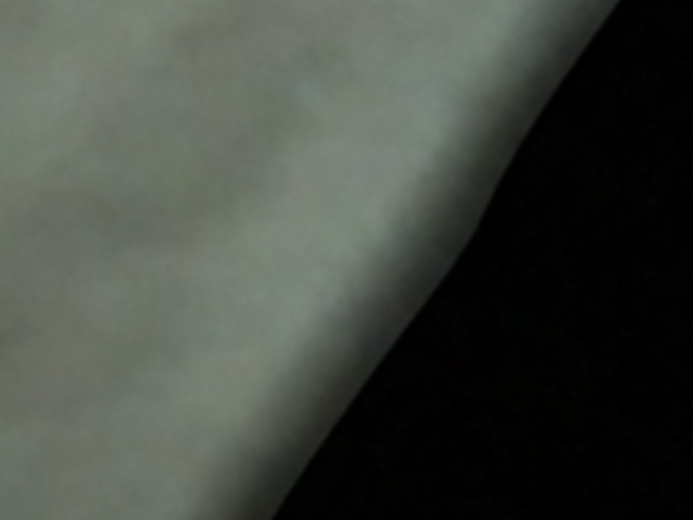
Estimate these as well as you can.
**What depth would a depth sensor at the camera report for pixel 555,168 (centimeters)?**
29.8 cm.

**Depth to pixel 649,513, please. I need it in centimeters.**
30.3 cm.

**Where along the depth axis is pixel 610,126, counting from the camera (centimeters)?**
29.4 cm.

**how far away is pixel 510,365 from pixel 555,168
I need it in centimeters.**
2.8 cm.

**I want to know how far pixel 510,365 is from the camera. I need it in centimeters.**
30.4 cm.

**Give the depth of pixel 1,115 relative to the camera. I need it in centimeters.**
31.6 cm.

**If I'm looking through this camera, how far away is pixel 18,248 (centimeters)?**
32.4 cm.

